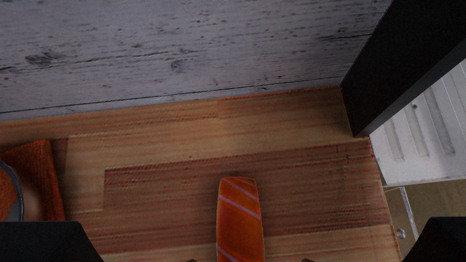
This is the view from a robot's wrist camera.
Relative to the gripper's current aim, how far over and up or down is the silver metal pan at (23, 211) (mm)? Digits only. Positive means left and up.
[+137, +10]
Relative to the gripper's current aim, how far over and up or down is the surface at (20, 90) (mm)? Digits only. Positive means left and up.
[+155, +71]
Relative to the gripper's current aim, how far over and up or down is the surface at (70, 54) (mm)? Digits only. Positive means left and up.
[+103, +99]
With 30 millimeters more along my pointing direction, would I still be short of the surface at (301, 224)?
Yes
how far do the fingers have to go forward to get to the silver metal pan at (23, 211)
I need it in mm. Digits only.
27
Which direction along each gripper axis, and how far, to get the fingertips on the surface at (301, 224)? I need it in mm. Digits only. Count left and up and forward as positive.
[-38, -15, +48]
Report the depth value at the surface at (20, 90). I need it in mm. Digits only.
198
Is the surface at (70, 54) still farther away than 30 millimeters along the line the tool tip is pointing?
Yes
